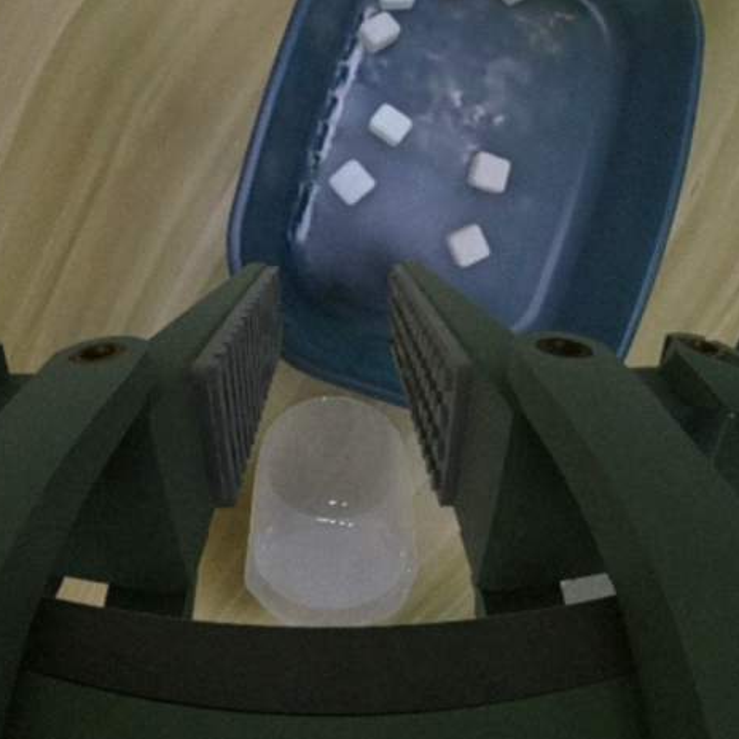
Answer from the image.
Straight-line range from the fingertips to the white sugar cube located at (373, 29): 14.5 cm.
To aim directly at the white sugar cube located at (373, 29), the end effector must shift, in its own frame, up.
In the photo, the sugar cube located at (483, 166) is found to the right of the gripper.
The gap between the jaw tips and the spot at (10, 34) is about 26.7 cm.
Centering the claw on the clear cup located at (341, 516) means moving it 0.2 cm to the right and 7.6 cm down.
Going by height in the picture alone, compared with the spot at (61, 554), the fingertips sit higher.
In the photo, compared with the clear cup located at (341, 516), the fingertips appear higher.
